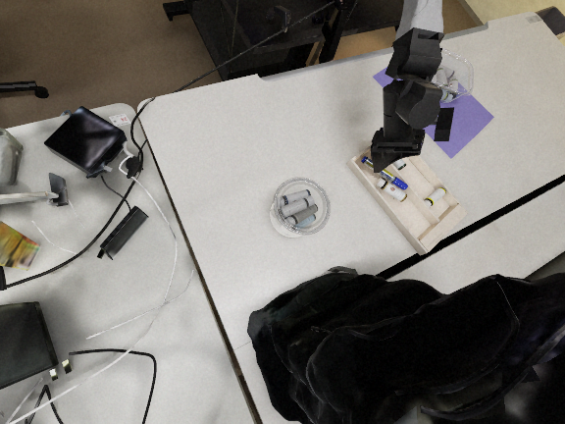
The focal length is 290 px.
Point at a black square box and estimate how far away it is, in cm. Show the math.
Location: (95, 147)
Edge pixels: (62, 123), (112, 159)
Span in the image = √((112 - 62)² + (159 - 123)²) = 62 px
True span ≈ 12.2 cm
Depth = focal length · true span / span in the image = 290 · 12.2 / 62 = 57.1 cm
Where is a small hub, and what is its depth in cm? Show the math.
Location: (128, 223)
Edge pixels: (105, 254), (142, 211)
Span in the image = √((142 - 105)² + (254 - 211)²) = 57 px
True span ≈ 10.4 cm
Depth = focal length · true span / span in the image = 290 · 10.4 / 57 = 52.9 cm
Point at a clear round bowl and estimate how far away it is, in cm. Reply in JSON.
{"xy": [275, 223], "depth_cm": 62.9}
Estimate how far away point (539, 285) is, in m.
0.295
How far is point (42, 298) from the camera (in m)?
0.525
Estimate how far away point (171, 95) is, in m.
0.709
